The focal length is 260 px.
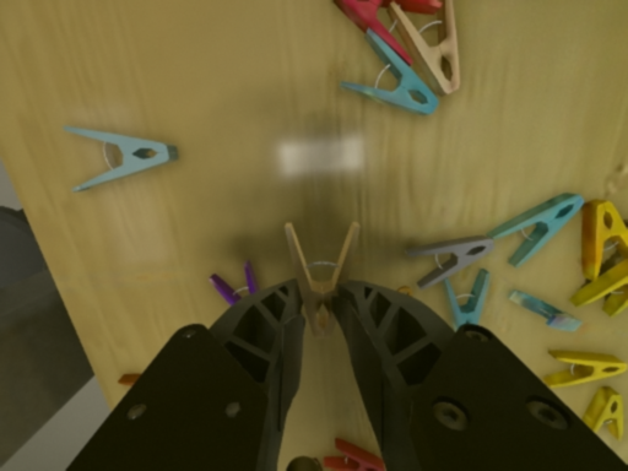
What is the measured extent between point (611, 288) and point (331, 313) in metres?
0.200

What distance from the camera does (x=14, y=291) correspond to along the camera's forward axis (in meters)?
0.249

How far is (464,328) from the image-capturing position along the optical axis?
0.061 metres

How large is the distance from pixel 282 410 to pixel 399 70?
161 millimetres

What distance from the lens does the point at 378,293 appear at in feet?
0.317

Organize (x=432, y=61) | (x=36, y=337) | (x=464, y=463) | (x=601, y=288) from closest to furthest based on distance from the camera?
(x=464, y=463), (x=432, y=61), (x=601, y=288), (x=36, y=337)

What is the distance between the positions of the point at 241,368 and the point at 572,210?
0.212 metres

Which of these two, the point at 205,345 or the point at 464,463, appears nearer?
the point at 464,463

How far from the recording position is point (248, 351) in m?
0.063

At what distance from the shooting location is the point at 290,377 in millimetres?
68

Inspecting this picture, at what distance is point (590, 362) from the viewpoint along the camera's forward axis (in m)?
0.194

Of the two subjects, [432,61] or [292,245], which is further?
[432,61]

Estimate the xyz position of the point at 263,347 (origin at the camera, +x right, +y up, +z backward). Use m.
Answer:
(-0.017, -0.037, -0.083)

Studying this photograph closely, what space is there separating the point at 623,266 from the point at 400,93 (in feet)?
0.616

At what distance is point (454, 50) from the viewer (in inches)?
5.34

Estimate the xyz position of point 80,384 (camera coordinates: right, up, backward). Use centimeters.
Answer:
(-22.2, -14.2, -24.4)

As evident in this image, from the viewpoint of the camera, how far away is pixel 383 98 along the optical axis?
5.63 inches
